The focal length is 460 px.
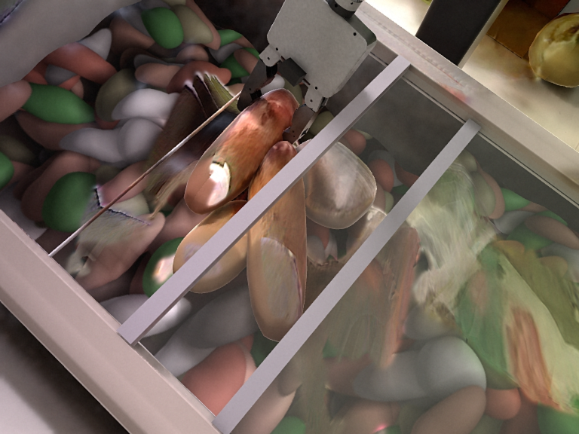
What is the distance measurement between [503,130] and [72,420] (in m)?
0.822

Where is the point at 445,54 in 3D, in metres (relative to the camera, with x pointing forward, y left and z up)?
(1.215, -0.408, 0.426)

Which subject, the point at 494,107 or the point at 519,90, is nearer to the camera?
the point at 494,107

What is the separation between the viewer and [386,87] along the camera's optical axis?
785 millimetres

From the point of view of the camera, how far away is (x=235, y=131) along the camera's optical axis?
34.29 inches

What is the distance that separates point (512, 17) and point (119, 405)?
2275 millimetres

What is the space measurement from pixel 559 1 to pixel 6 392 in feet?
8.008

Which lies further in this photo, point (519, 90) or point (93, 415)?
point (519, 90)

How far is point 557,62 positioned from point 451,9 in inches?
40.54

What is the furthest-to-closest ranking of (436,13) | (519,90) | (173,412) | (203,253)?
(519,90), (436,13), (203,253), (173,412)

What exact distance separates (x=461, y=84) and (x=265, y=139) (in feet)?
1.185

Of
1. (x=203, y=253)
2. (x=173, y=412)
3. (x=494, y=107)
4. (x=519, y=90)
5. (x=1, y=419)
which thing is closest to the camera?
(x=1, y=419)

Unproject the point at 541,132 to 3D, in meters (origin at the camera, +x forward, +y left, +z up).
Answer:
(0.787, -0.428, 0.143)

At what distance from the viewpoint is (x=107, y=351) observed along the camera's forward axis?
1.887 feet

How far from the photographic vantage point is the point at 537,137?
30.89 inches

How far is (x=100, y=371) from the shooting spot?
0.562 metres

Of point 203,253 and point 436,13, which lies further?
point 436,13

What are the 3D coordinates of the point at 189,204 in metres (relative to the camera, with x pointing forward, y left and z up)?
(0.842, 0.181, 0.023)

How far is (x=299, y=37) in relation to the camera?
765 mm

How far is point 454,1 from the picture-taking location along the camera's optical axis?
109.6 centimetres

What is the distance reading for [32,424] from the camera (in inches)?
21.31

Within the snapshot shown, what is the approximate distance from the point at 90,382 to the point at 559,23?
2.142 metres

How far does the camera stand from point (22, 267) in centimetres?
60.2
